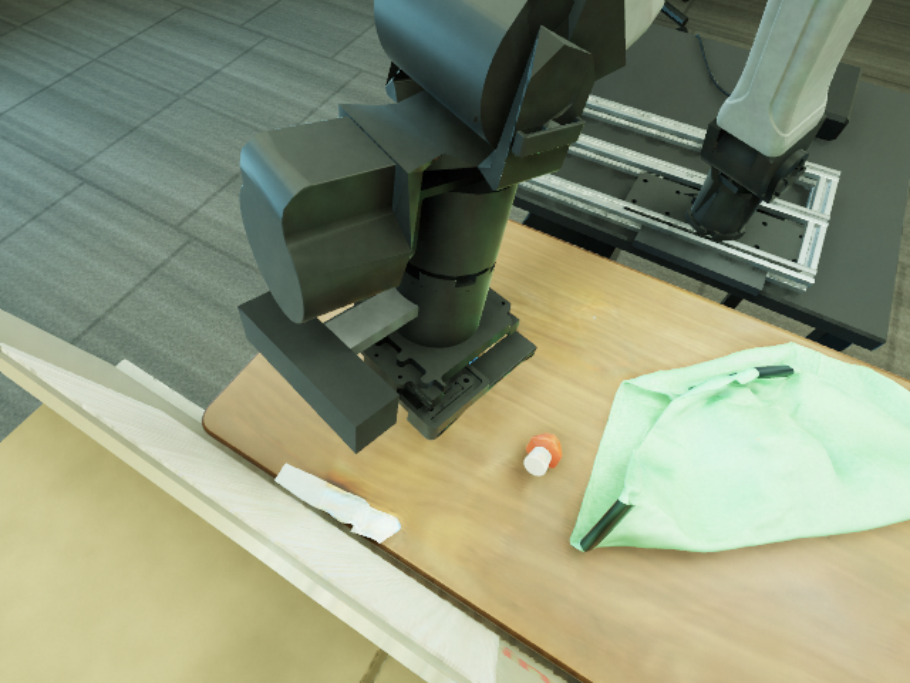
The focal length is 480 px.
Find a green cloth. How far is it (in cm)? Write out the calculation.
Position in the image: (856, 426)
Opposite edges: (724, 357), (751, 546)
Size in the image = √((751 - 724)² + (546 - 357)²) = 191 px
Real size ≈ 14.9 cm
Distance from the camera = focal length · real size / size in the image = 480 · 14.9 / 191 = 37.4 cm
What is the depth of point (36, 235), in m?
1.50
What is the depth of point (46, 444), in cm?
27.7
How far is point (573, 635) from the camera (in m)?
0.31
